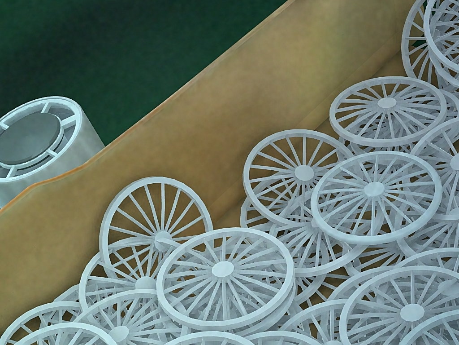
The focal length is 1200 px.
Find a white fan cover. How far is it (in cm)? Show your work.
Pixel: (378, 194)
Edges: (311, 208), (441, 187)
Size in pixels = √((441 - 311)² + (208 - 187)²) = 132 px
True size ≈ 5.2 cm
Distance = focal length · true size / size in pixels = 1200 · 5.2 / 132 = 47.3 cm
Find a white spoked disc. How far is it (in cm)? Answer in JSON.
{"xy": [302, 175], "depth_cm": 50.7}
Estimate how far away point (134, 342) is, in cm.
44.4
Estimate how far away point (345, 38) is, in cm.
55.2
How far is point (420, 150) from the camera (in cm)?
49.3
